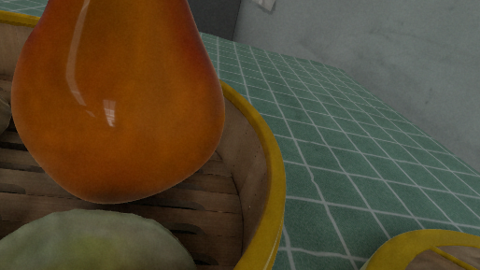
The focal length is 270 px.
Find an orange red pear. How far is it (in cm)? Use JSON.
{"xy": [124, 107], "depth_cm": 7.8}
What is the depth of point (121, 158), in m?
0.083
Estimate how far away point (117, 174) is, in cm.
8.6
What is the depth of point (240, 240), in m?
0.112
